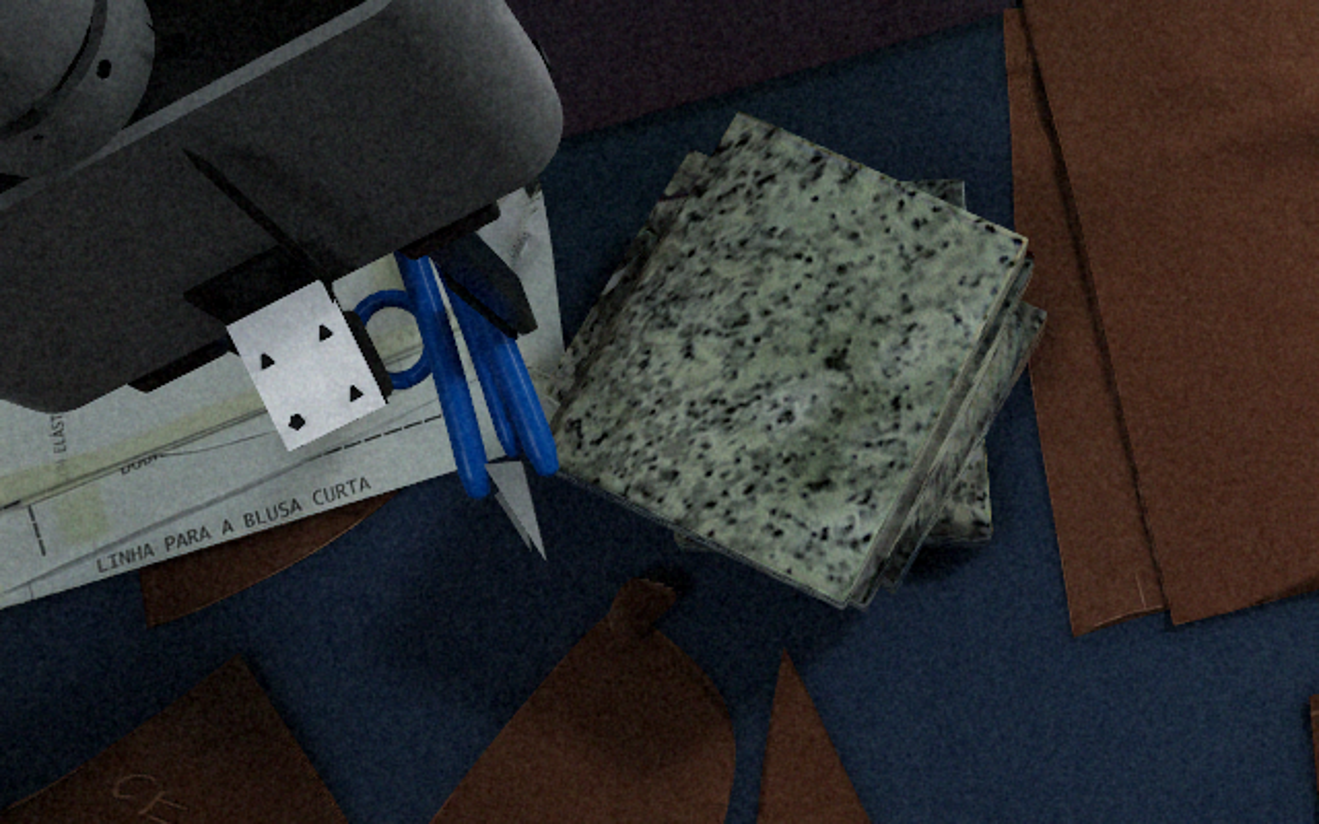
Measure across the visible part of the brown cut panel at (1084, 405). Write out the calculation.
True span ≈ 25.3 cm
Endpoints: (1018, 8), (1121, 624)
Apparent span = sqrt((1121 - 1018)^2 + (624 - 8)^2) = 625 px
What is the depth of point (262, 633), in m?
0.593
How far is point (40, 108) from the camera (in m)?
0.280
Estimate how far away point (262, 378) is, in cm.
36.4
